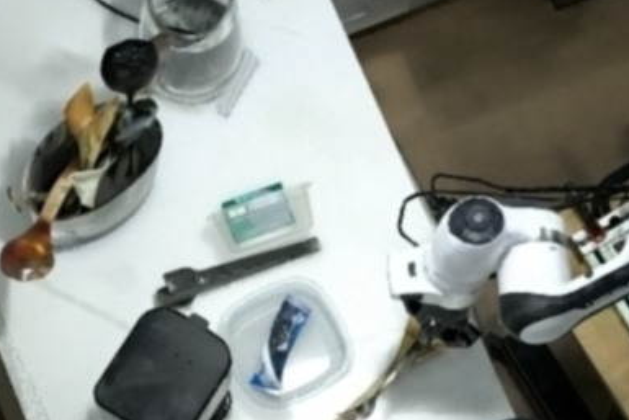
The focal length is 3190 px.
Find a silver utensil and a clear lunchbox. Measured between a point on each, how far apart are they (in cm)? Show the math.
Silver utensil: at (178, 298), depth: about 450.0 cm
Clear lunchbox: at (322, 342), depth: about 448.2 cm
Gap across the image: about 21.2 cm
Depth gap = 450.0 - 448.2 = 1.8 cm
Distance = sqrt(gap across the image^2 + depth gap^2) = sqrt(21.2^2 + 1.8^2) = 21.3 cm
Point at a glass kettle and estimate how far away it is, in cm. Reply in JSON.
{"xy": [206, 62], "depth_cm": 444.7}
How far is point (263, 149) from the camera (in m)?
4.572
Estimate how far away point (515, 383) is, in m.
5.414
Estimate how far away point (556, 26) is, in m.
5.616
